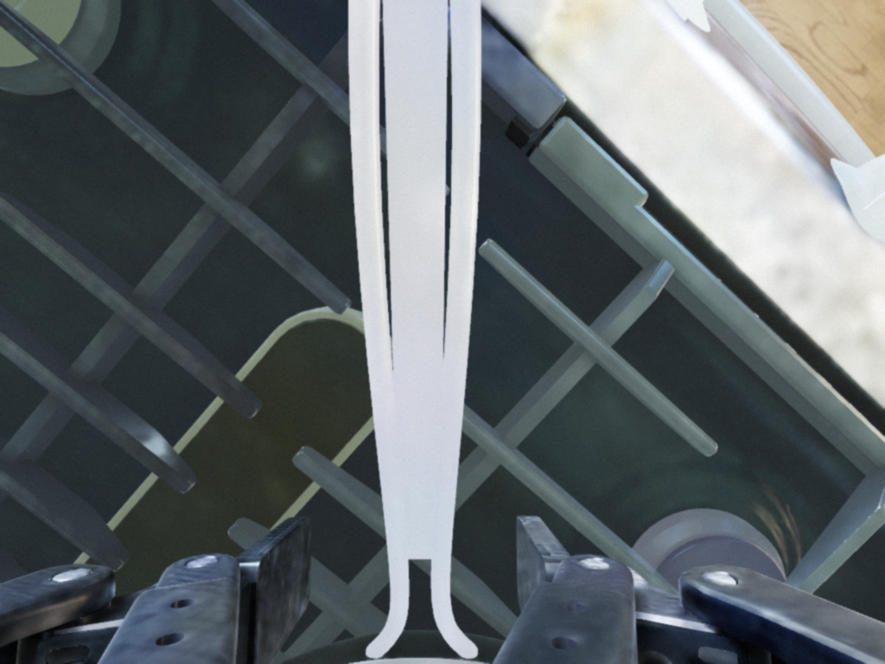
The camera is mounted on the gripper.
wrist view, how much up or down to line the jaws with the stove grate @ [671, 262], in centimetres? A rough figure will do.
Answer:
10cm up
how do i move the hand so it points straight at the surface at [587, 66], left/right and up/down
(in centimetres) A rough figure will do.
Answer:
7cm right, 18cm up
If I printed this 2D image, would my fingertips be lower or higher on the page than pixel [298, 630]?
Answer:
higher
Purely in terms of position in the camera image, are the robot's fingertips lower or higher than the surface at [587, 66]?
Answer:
lower
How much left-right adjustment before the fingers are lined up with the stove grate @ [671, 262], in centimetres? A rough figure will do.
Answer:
10cm right
